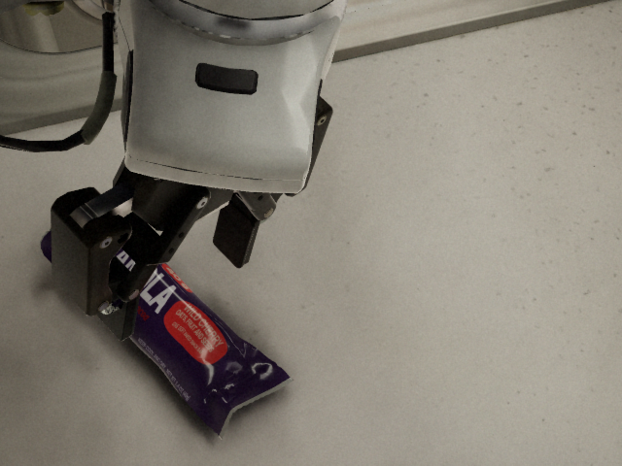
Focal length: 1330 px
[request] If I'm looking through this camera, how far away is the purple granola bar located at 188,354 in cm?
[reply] ~65.1 cm
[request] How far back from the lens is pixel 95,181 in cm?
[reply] ~72.6 cm
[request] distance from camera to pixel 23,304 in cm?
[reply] ~68.2 cm
